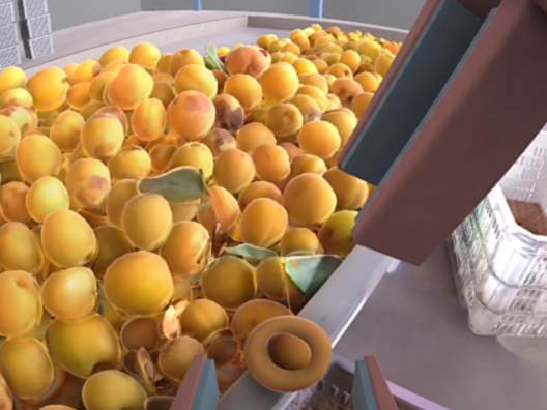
<question>In terms of distance from the camera, does the point at (114, 294) exceed the point at (291, 354)? (yes/no)</question>
<answer>yes</answer>
<question>Next, the distance between the point at (208, 81) and the point at (393, 313). I need it in centimetres.</question>
<answer>61.9</answer>
<question>what depth is the point at (7, 135) at
I need it in centimetres.</question>
<answer>21.1</answer>
<question>please estimate depth for the point at (114, 149)
I need it in centimetres.</question>
<answer>23.2</answer>
<question>Can you tell how far the point at (414, 356) is from the camera (centimetres)?</question>
<answer>62.4</answer>
